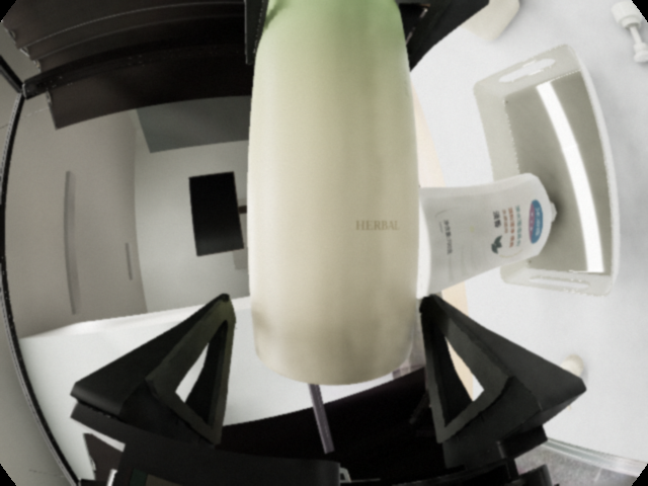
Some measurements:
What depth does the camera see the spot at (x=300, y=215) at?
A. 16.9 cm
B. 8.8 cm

B. 8.8 cm

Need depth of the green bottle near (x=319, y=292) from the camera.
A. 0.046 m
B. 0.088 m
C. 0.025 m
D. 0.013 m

B. 0.088 m

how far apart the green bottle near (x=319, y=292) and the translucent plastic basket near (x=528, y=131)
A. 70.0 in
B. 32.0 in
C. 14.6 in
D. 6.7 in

C. 14.6 in

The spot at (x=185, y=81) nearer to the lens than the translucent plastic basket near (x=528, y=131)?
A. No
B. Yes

A. No

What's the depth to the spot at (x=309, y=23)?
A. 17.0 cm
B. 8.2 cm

B. 8.2 cm

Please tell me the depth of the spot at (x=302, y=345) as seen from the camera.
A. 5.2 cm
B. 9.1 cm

B. 9.1 cm

